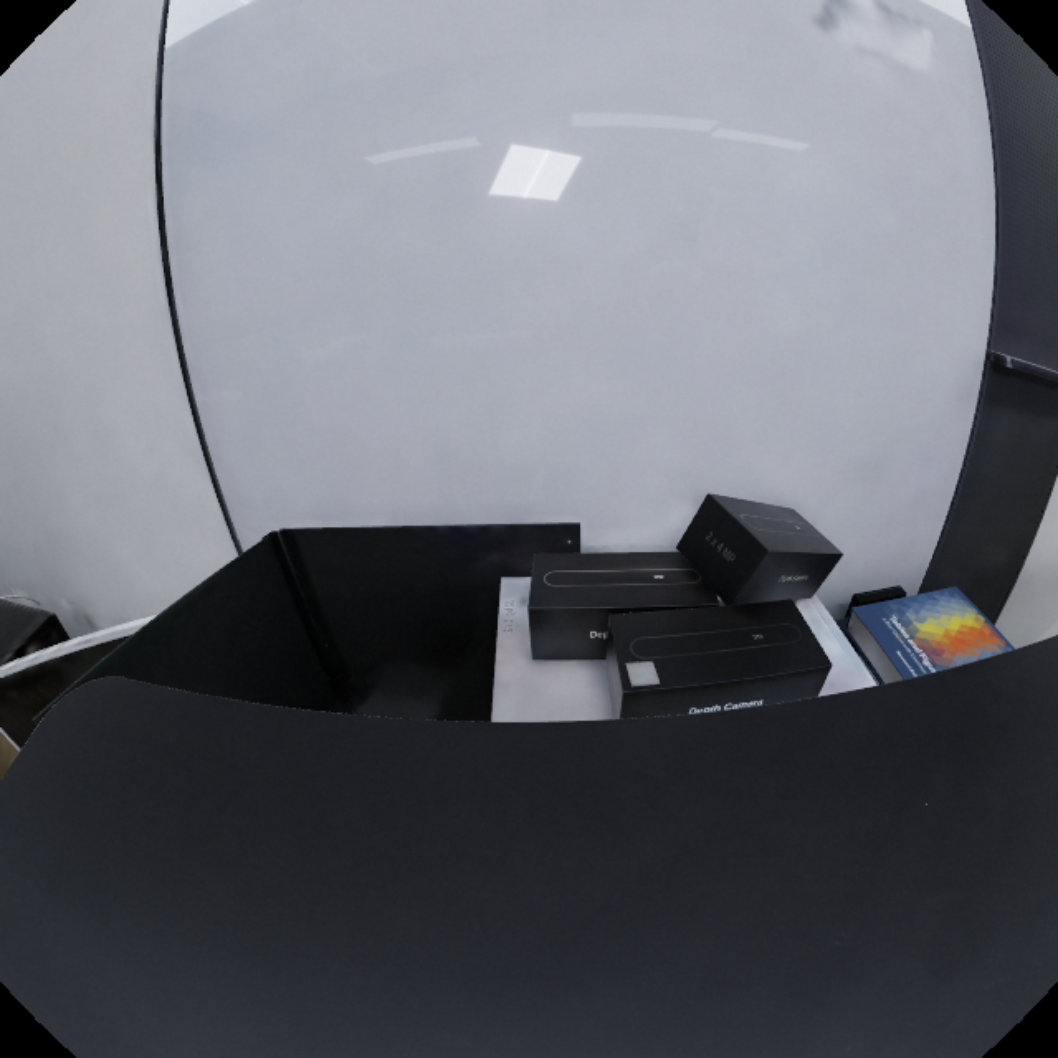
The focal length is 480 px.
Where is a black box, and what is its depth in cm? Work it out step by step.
Location: (561, 630)
Opposite edges: (527, 608), (718, 602)
Span in pixels = √((718 − 527)² + (608 − 602)²) = 191 px
Physical span ≈ 19.5 cm
Depth = focal length × physical span ÷ span in pixels = 480 × 19.5 ÷ 191 = 49.0 cm
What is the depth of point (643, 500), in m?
0.61
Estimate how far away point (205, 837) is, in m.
0.14
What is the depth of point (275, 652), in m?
0.67
